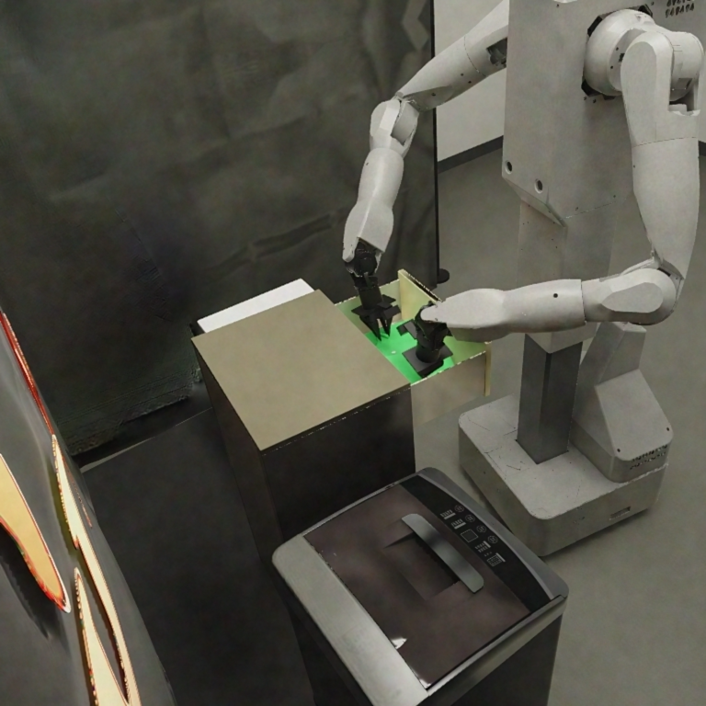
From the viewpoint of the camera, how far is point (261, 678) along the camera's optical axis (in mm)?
1948

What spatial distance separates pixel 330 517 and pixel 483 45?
3.773ft

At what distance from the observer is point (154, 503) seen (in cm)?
248.7

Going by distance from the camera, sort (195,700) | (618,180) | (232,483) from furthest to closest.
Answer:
(232,483) → (195,700) → (618,180)

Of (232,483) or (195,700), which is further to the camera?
(232,483)

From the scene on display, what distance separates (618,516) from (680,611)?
0.315 metres

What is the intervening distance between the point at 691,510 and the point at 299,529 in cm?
141.7

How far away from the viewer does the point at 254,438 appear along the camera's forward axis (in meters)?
1.390

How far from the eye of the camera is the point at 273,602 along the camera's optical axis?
2.131m

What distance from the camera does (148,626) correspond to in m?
2.109

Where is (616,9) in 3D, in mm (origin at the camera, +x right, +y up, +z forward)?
(506, 659, 1312)

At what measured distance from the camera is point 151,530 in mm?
2392

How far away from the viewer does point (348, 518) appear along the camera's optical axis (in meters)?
1.505

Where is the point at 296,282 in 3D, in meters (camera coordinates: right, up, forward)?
(-0.211, 0.262, 2.546)

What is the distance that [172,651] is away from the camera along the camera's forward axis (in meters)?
2.039

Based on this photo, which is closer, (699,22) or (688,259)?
(688,259)

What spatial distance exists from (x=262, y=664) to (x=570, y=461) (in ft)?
3.653
